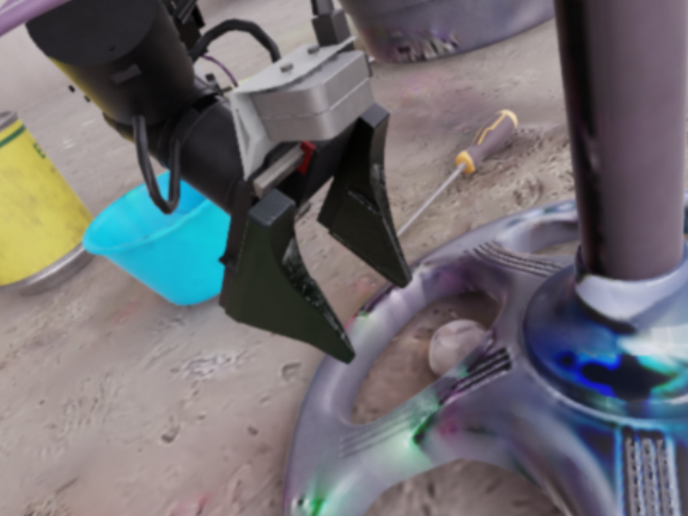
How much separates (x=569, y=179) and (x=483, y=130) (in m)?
0.122

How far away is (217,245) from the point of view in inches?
20.32

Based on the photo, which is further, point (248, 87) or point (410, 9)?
point (410, 9)

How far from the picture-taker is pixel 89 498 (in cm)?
38.6

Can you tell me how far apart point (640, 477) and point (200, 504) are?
0.274 meters

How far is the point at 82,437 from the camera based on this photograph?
44.5 cm

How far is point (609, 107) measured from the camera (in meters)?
0.163

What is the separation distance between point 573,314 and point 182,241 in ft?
1.188

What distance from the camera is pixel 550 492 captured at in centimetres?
23.2

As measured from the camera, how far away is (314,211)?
63.0 centimetres

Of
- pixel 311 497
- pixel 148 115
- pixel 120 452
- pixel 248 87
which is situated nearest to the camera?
pixel 248 87

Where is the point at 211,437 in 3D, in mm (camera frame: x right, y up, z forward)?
(-102, -139, 391)

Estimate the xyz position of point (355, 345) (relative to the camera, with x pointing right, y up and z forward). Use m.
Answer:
(0.009, -0.065, 0.380)

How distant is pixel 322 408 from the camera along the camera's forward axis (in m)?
0.337

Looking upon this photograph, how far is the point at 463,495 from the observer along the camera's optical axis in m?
0.288

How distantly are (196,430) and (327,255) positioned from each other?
22.0 cm

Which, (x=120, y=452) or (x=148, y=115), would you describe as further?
(x=120, y=452)

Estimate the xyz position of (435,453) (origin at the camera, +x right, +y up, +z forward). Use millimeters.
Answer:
(49, -104, 270)

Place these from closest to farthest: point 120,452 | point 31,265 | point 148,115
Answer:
point 148,115 < point 120,452 < point 31,265

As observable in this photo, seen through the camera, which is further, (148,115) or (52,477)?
(52,477)

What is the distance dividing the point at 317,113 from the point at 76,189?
1052 mm

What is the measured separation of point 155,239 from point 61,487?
21.5 cm

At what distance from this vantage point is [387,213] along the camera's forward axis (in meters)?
0.332
